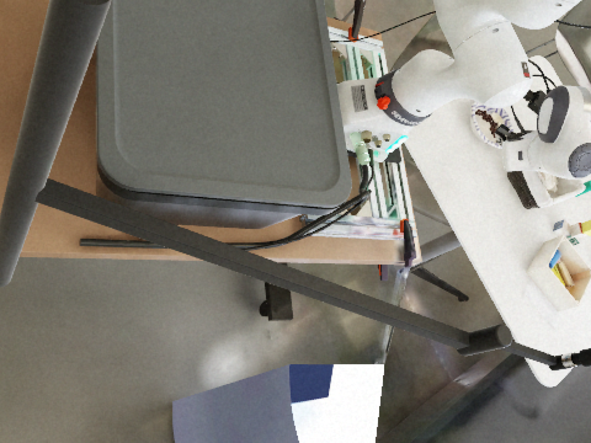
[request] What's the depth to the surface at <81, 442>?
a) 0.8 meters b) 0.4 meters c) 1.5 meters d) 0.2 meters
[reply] c
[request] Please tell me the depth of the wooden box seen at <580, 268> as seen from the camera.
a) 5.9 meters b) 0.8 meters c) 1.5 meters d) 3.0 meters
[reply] c
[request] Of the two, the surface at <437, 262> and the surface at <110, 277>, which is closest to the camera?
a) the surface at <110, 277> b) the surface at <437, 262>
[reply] a
